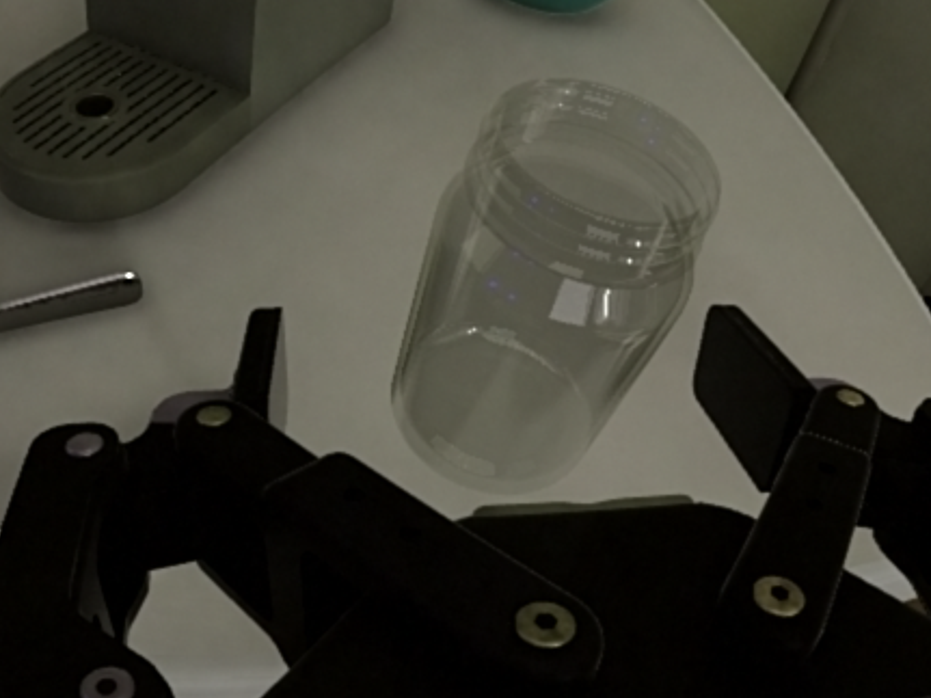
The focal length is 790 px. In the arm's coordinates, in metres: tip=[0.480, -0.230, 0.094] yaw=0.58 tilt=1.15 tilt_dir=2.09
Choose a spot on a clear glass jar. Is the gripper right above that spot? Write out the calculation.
Clear glass jar: at (547, 314)
Spot straight below the gripper: (400, 547)
Error right in the image: about 0.024 m
Error up in the image: about 0.022 m
Image right, in the arm's axes = (cos(yaw), sin(yaw)) = (cos(0.58), sin(0.58)) = (0.836, 0.548)
Image up, in the arm's axes = (-sin(yaw), cos(yaw)) = (-0.548, 0.836)
Move = error right * image right + error up * image up = 0.024 * (0.836, 0.548) + 0.022 * (-0.548, 0.836) = (0.008, 0.032) m
Target = tip + move = (0.480, -0.230) + (0.008, 0.032) = (0.488, -0.198) m
Distance to move = sqrt(0.008^2 + 0.032^2) = 0.033 m
Lined up (within 0.02 m)? 0.033 >= 0.02, so no
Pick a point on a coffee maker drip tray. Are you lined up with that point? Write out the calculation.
Coffee maker drip tray: at (169, 169)
Spot straight below the gripper: (400, 547)
Error right in the image: about -0.096 m
Error up in the image: about 0.160 m
Image right, in the arm's axes = (cos(yaw), sin(yaw)) = (cos(0.58), sin(0.58)) = (0.836, 0.548)
Image up, in the arm's axes = (-sin(yaw), cos(yaw)) = (-0.548, 0.836)
Move = error right * image right + error up * image up = -0.096 * (0.836, 0.548) + 0.160 * (-0.548, 0.836) = (-0.168, 0.081) m
Target = tip + move = (0.480, -0.230) + (-0.168, 0.081) = (0.312, -0.149) m
Distance to move = sqrt((-0.168)^2 + 0.081^2) = 0.187 m
Lined up (within 0.02 m)? 0.187 >= 0.02, so no
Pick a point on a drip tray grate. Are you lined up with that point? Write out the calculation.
Drip tray grate: at (106, 119)
Spot straight below the gripper: (400, 547)
Error right in the image: about -0.129 m
Error up in the image: about 0.185 m
Image right, in the arm's axes = (cos(yaw), sin(yaw)) = (cos(0.58), sin(0.58)) = (0.836, 0.548)
Image up, in the arm's axes = (-sin(yaw), cos(yaw)) = (-0.548, 0.836)
Move = error right * image right + error up * image up = -0.129 * (0.836, 0.548) + 0.185 * (-0.548, 0.836) = (-0.209, 0.084) m
Target = tip + move = (0.480, -0.230) + (-0.209, 0.084) = (0.271, -0.146) m
Distance to move = sqrt((-0.209)^2 + 0.084^2) = 0.225 m
Lined up (within 0.02 m)? 0.225 >= 0.02, so no
